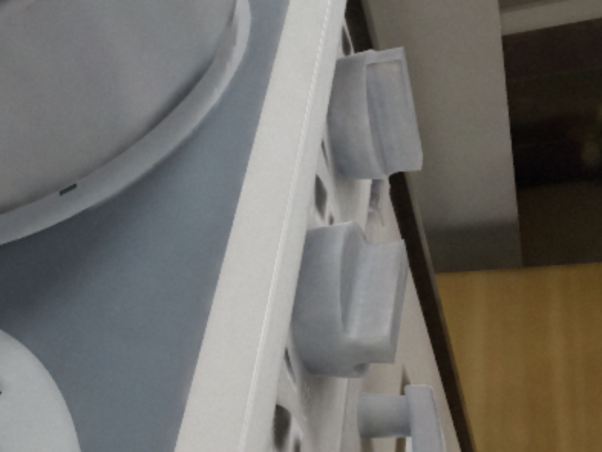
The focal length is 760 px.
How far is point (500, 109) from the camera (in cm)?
72.5
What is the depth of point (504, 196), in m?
0.808
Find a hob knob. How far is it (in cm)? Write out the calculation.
Position in the image: (368, 135)
Edges: (359, 52), (381, 179)
Size in pixels = sqrt((381 - 359)^2 + (179 - 52)^2) = 129 px
Real size ≈ 3.9 cm
Depth = focal length * real size / size in pixels = 760 * 3.9 / 129 = 23.0 cm
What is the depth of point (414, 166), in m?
0.241
